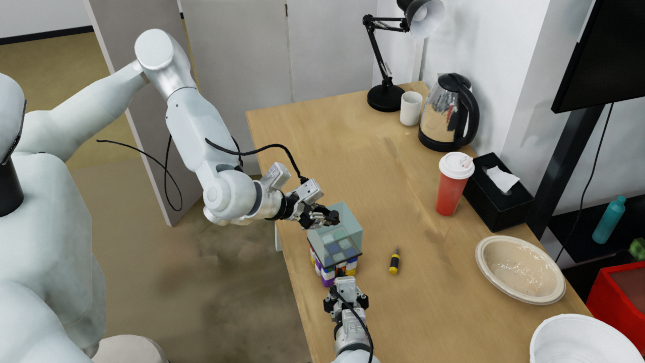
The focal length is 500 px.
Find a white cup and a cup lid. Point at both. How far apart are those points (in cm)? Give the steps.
White cup: pixel (410, 108), depth: about 165.5 cm
Cup lid: pixel (445, 166), depth: about 130.1 cm
Gap across the image: about 20.4 cm
Depth gap = 165.5 - 130.1 = 35.4 cm
Straight-line distance = sqrt(gap across the image^2 + depth gap^2) = sqrt(20.4^2 + 35.4^2) = 40.9 cm
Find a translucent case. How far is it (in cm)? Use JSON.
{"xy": [348, 232], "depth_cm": 115.7}
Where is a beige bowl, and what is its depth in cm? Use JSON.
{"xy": [544, 284], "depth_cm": 123.2}
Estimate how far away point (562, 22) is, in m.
1.20
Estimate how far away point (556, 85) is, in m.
1.35
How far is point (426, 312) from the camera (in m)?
1.22
